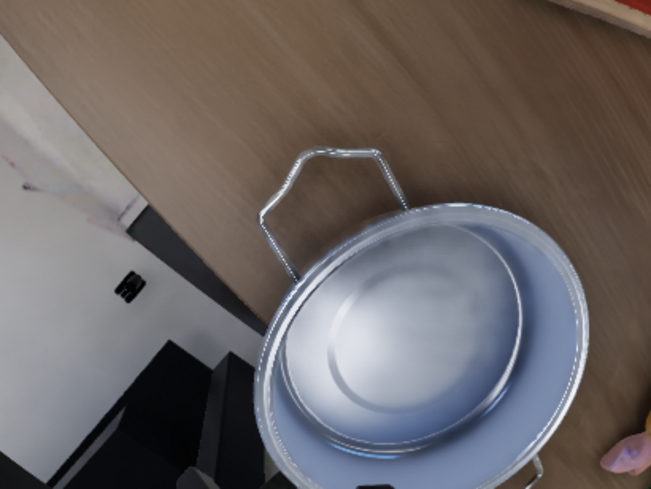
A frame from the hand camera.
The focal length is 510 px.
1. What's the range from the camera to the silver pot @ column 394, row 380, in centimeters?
~16.4cm
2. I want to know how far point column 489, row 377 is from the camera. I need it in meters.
~0.170m
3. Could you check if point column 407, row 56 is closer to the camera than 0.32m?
yes
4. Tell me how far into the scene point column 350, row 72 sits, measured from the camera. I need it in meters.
~0.141m
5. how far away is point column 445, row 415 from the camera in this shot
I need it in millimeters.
~171mm
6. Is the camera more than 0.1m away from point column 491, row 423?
yes
